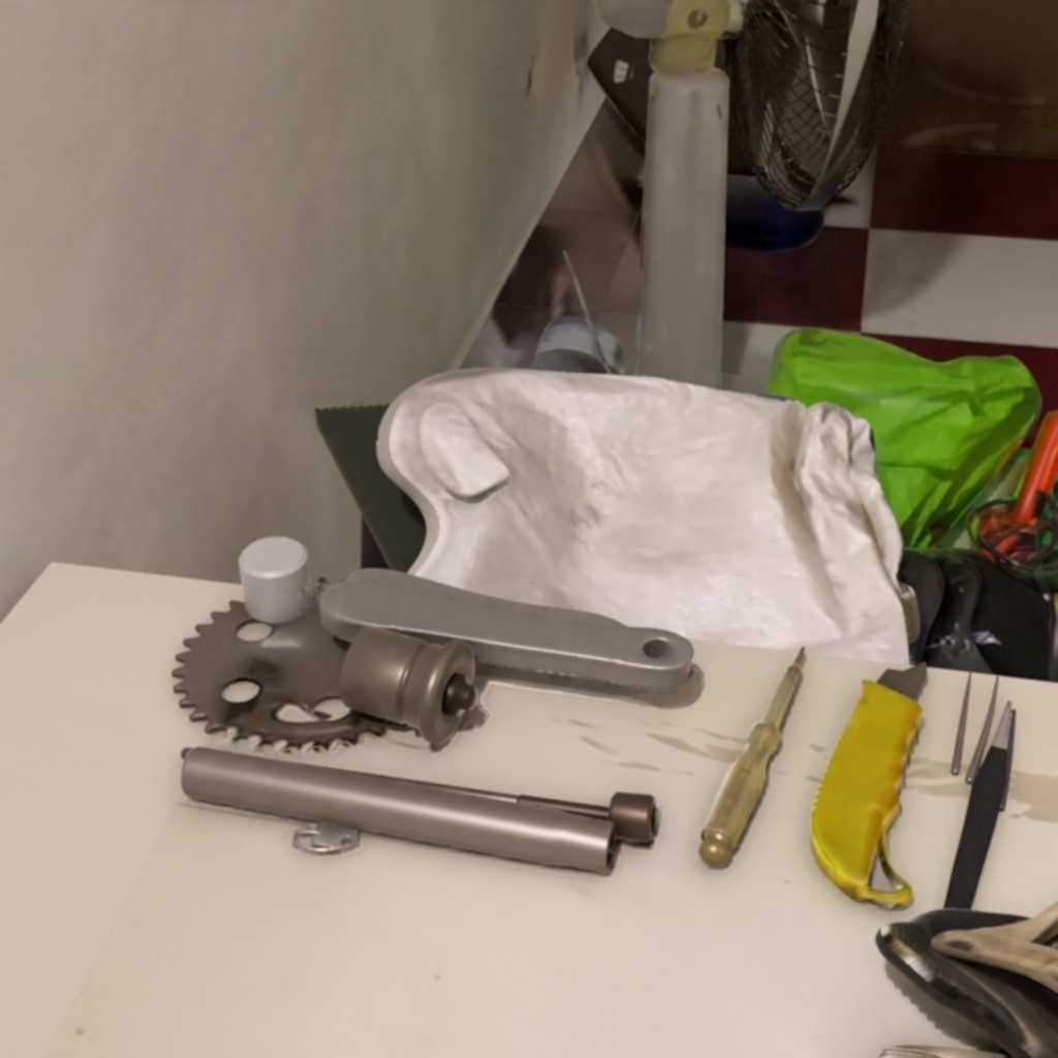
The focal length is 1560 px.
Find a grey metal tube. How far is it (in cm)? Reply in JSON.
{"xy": [348, 796], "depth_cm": 64.7}
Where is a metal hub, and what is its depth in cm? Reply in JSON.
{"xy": [386, 678], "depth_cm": 68.5}
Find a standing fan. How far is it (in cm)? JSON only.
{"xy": [686, 312], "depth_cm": 149.5}
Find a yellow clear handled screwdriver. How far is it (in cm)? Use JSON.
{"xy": [734, 805], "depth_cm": 64.5}
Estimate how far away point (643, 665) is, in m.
0.69
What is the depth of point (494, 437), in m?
0.93
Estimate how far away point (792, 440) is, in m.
0.98
